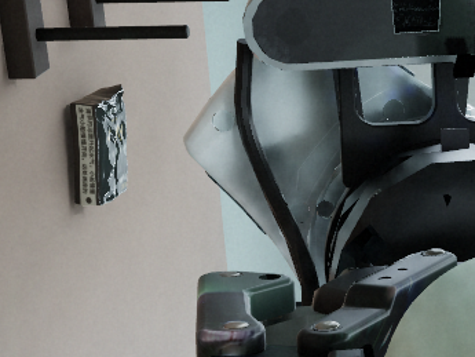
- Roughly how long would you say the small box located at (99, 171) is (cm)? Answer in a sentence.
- The true length of the small box located at (99, 171), not its pixel size, is 8.3 centimeters.
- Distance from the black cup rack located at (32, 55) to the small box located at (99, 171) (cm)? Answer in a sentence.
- Between the small box located at (99, 171) and the black cup rack located at (32, 55), the distance is 12.1 centimeters.
